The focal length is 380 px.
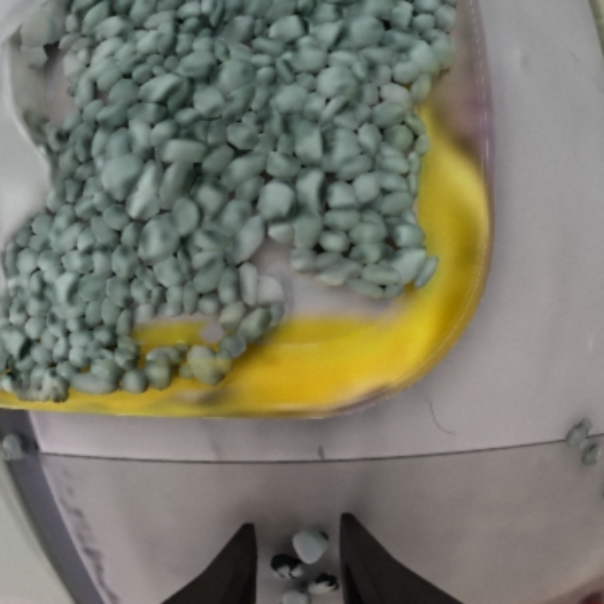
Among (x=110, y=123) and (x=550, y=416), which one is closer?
(x=110, y=123)

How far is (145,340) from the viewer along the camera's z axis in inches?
3.32

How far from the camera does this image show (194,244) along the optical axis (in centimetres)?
7.6

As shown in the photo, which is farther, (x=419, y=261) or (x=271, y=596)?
(x=271, y=596)

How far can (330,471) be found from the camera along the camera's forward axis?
94 mm

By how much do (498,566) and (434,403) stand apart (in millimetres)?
84

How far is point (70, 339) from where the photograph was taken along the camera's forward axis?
0.253 ft

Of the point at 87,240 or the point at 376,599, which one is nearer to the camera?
the point at 376,599

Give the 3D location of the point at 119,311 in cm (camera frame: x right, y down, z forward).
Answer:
(-4.2, 0.1, 8.0)

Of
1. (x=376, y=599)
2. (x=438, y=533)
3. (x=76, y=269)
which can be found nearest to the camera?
(x=376, y=599)

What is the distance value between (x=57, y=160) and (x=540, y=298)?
0.406 feet

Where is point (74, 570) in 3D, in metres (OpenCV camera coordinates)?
(-0.093, 0.104, 0.103)

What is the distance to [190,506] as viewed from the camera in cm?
9.5

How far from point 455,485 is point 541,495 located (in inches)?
1.53

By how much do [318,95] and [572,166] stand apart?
71 mm

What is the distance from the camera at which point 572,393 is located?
9.2 centimetres

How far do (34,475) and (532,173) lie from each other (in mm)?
176

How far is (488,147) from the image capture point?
2.67 inches

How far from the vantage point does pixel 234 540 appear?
8.1 cm

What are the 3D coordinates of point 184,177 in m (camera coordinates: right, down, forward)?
(-0.023, -0.026, 0.071)

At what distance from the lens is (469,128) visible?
0.228ft

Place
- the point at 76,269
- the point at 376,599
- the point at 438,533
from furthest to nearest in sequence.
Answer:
the point at 438,533 > the point at 76,269 > the point at 376,599

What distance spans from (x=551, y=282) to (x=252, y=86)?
8.7 cm
